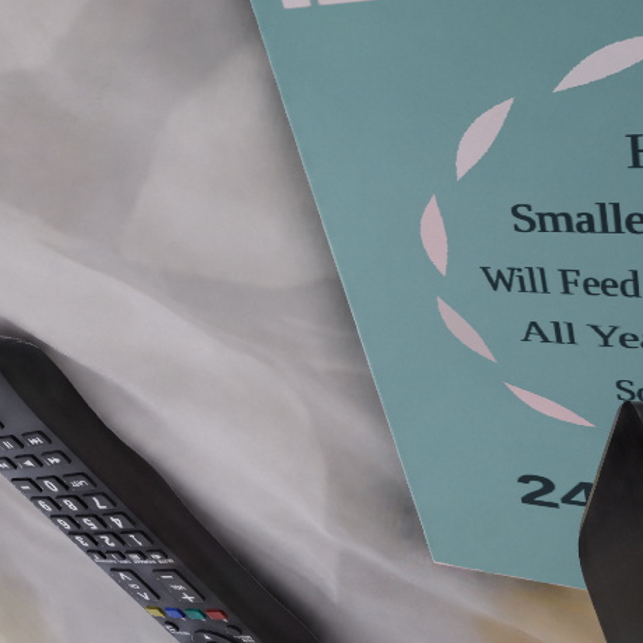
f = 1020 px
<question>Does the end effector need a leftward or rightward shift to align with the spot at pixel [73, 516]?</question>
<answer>Left</answer>
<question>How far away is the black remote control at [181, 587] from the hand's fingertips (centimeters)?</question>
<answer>28.2 cm</answer>
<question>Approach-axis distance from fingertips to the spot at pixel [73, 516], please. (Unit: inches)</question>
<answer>6.4 in</answer>
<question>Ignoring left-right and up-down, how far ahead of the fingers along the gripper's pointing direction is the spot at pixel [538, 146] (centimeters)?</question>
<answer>9.0 cm</answer>
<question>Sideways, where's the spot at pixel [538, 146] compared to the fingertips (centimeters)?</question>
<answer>Right: 6.3 cm</answer>
